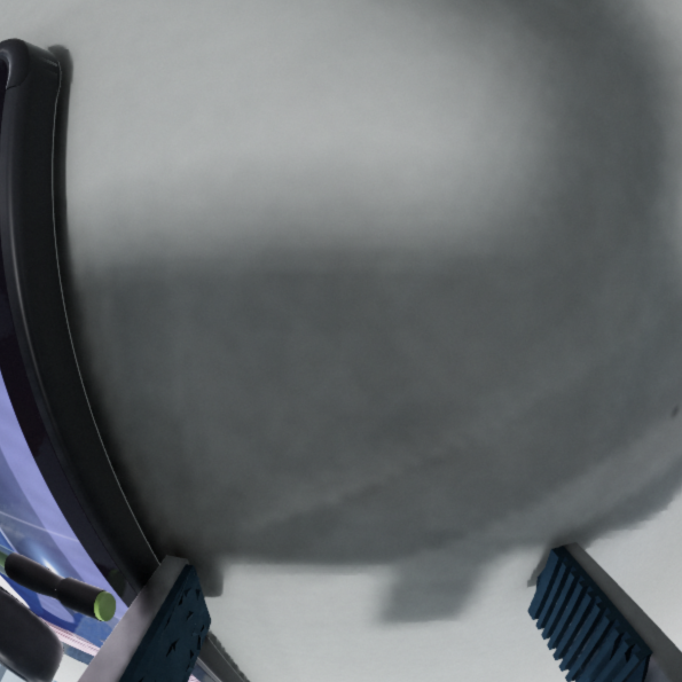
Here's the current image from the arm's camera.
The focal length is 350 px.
measured depth of the green writing utensil at pixel (65, 589) (centimetres) ... 5.4
spatial distance the green writing utensil at pixel (65, 589) to pixel (508, 481) (centimetres) ... 11.2
est. distance pixel (164, 461) to pixel (412, 102) (centimetres) ... 7.4
more remote of pixel (412, 102) and pixel (480, 676) ... pixel (480, 676)
pixel (451, 564) range from camera (centimetres) ... 6.8
pixel (508, 481) camera distance (centimetres) ... 6.0
